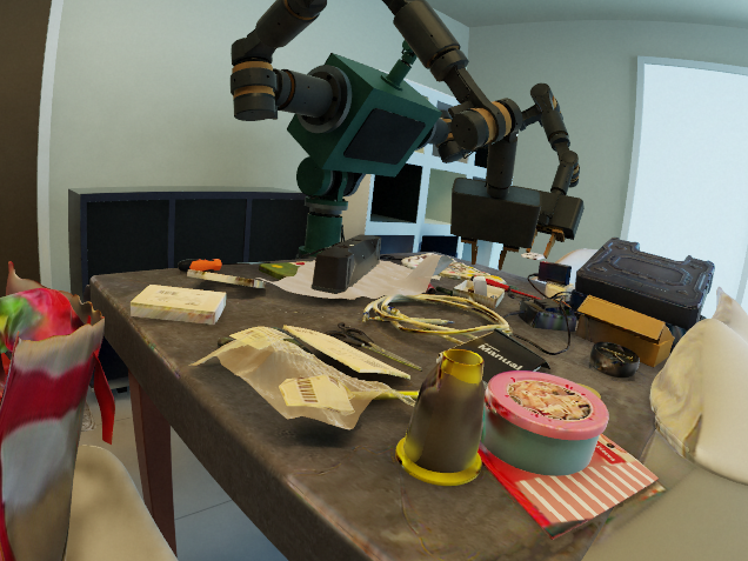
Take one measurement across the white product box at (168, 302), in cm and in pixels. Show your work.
True size ≈ 11.8 cm
Edges: (133, 299), (223, 309)
Apparent size = √((223 − 133)² + (309 − 299)²) = 91 px
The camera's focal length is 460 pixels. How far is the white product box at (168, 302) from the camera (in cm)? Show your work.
Distance from the camera = focal length × true size / apparent size = 460 × 11.8 / 91 = 59.6 cm
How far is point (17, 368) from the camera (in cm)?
29.9
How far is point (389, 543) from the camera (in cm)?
24.2
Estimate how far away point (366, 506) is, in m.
0.275
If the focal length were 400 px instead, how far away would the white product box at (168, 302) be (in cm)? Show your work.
Distance from the camera = focal length × true size / apparent size = 400 × 11.8 / 91 = 51.9 cm
